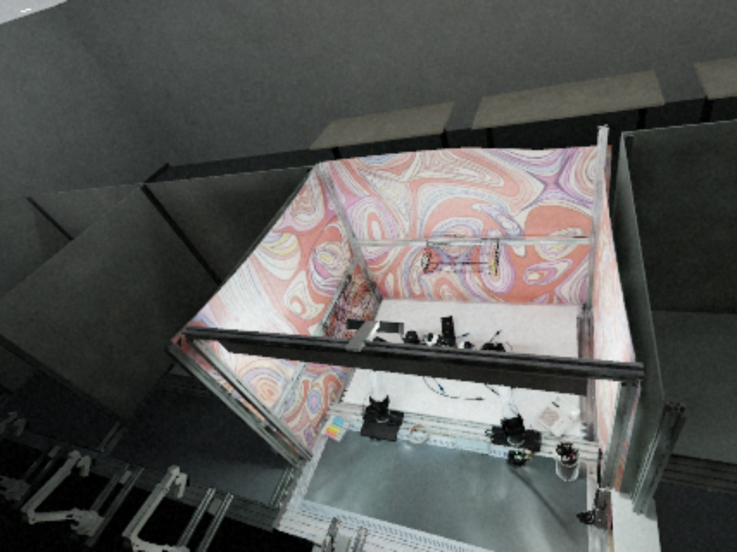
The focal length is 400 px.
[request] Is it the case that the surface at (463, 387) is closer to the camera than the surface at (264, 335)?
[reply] Nope
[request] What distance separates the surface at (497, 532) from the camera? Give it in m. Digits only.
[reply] 1.46
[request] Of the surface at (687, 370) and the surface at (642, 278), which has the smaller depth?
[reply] surface at (642, 278)
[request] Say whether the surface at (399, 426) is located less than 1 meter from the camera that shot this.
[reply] Nope
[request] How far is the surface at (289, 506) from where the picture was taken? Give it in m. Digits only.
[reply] 1.79
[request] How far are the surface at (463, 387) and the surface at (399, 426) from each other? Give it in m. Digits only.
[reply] 0.35
